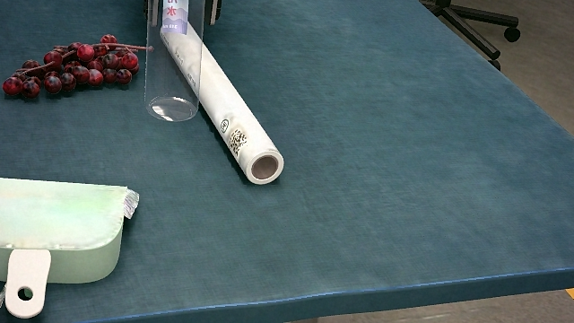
1. The long white tube at 254,157 — depth?
859 millimeters
2. Need depth of the clear water bottle at 181,97 from the camera.
941 millimeters
3. Is pixel 84,270 more than 300 millimeters from where the picture was taken? Answer yes or no.
Yes
4. Pixel 31,64 is further than pixel 152,298 by how much?
236 millimeters
5. what is distance of the dustpan at 87,247 to the camera
706 millimeters
6. Which has more distance from the camera: pixel 312,210 or pixel 60,21?
Pixel 60,21
7. Find the distance between pixel 460,258 and the camera.
828 millimeters
